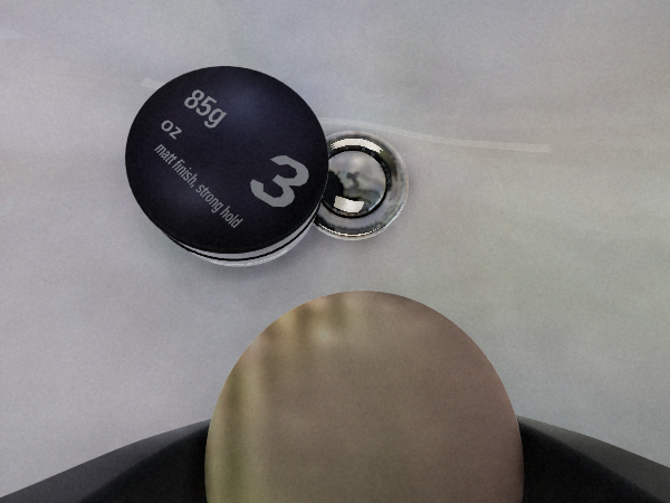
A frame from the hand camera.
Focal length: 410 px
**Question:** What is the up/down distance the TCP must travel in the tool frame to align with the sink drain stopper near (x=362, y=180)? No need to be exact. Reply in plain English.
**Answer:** Just 0.09 m up.

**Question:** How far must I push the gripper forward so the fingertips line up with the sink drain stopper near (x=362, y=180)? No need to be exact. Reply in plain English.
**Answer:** Estimated 0.06 m.

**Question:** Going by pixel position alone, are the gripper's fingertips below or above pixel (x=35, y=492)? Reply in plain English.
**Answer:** The gripper's fingertips appear above pixel (x=35, y=492) in the image.

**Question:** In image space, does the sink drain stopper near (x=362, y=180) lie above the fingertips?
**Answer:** Yes.

